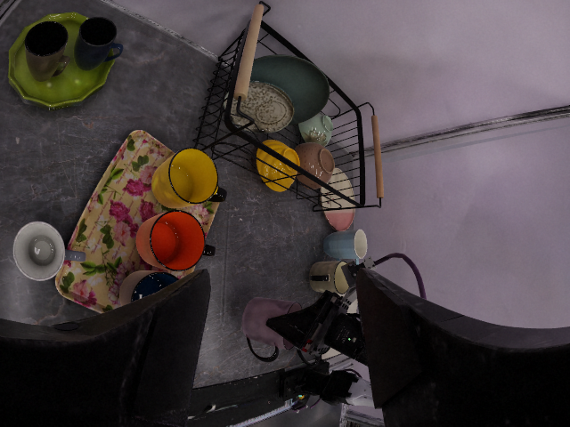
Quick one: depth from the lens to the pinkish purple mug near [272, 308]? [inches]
around 17.5 in
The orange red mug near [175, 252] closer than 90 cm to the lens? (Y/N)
Y
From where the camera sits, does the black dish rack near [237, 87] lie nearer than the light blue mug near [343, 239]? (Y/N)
Y
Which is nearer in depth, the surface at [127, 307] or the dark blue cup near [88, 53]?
the surface at [127, 307]
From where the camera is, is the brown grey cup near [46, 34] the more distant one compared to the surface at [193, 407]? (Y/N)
N
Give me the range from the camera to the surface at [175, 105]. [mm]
around 468 mm
